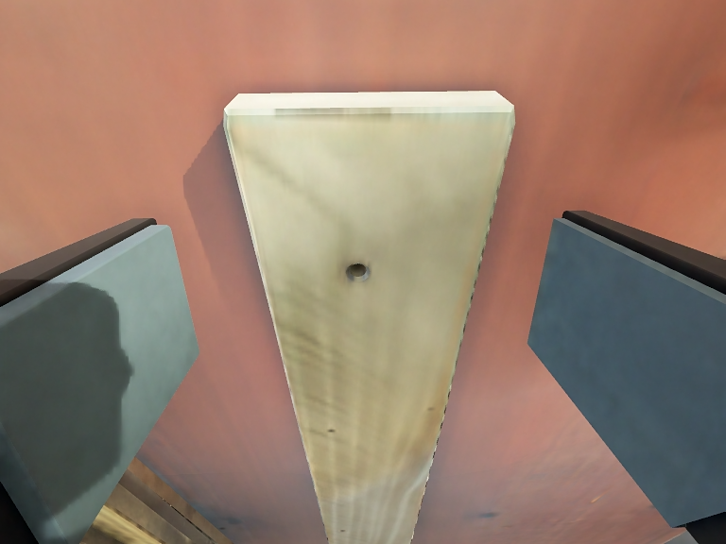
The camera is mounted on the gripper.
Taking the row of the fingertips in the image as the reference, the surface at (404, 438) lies below it.
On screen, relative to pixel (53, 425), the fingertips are higher.
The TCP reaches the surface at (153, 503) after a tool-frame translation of 10 cm to the left, 13 cm down and 5 cm forward.
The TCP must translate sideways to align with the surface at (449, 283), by 2 cm to the right.
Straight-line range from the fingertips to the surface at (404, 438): 9 cm.
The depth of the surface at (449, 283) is 9 cm.
